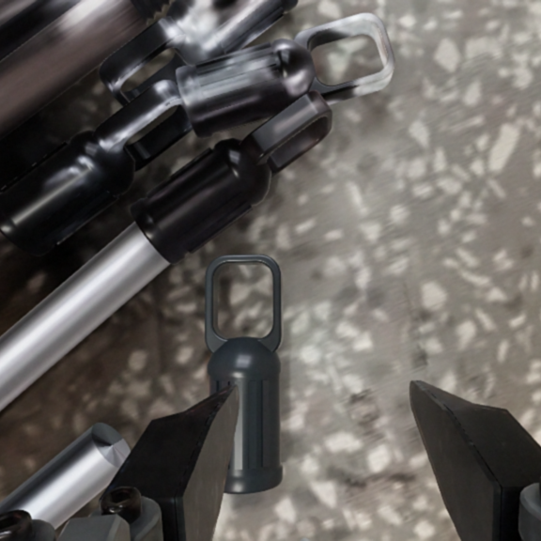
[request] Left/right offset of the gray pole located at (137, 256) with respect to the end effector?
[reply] 67 millimetres left
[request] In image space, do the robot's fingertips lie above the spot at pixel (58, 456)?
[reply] yes
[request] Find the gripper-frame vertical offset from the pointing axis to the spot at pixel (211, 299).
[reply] 15 millimetres up
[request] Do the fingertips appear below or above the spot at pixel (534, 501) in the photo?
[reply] above
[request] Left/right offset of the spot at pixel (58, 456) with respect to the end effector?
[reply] 94 millimetres left
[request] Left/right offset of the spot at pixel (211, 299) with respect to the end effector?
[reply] 39 millimetres left
